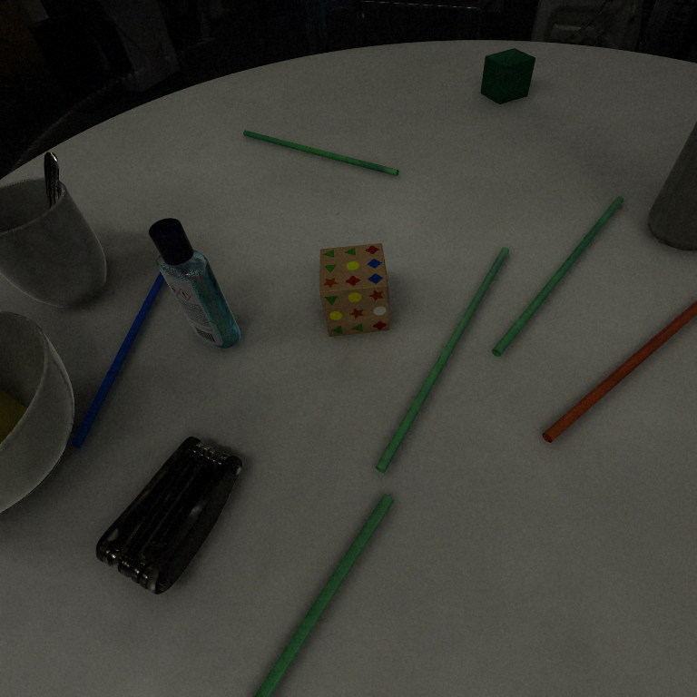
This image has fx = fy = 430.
**I'd like to know the distance between the small teal bottle located at <196, 292> and pixel <335, 241>. [cm] Just the number.**
18.2

**Compute the depth of the blue stick located at <103, 390> in camera coordinates. [cm] Just the number.**
35.2

**What's the distance to the puzzle cube located at <365, 311> from the camera position? [cm] Just the number.**
35.2

**How far away from the viewer does the small teal bottle located at <196, 292> sit? [cm] Just the number.**
32.3

**which one is more distant the green stick located at <501, 345> or pixel <398, 503>**
green stick located at <501, 345>

**I need to know: is pixel <339, 603> over 20 cm from the camera? (yes/no)**
Yes.

**How far back from the lens is pixel <164, 528>? [cm] Just the number.**
26.8

**If I'm looking through this camera, how far away is pixel <45, 221>? [cm] Just the number.**
36.0

